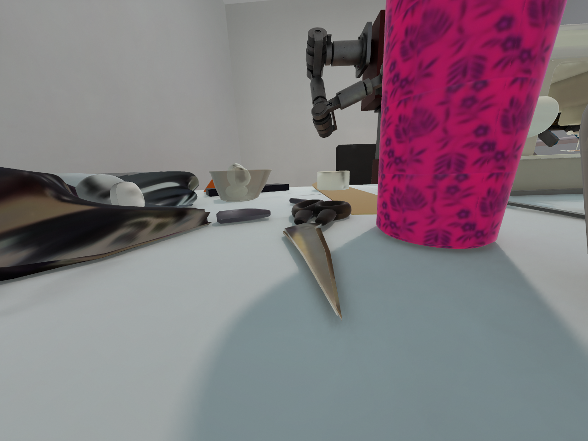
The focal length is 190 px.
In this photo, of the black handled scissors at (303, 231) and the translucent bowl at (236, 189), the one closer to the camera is the black handled scissors.
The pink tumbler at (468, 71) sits 4.4 in from the camera.
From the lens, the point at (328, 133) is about 31.6 in away.
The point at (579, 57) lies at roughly 13.0 in from the camera.
